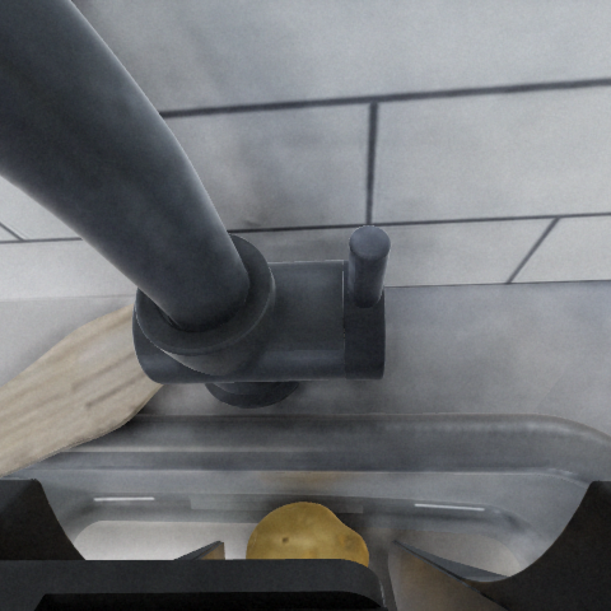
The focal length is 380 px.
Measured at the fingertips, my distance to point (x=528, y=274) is 4.9 in.
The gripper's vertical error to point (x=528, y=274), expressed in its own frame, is 4.0 in up.
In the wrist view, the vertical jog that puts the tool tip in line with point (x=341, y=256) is 4.2 in up.
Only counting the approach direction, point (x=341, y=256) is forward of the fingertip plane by 0.3 in.
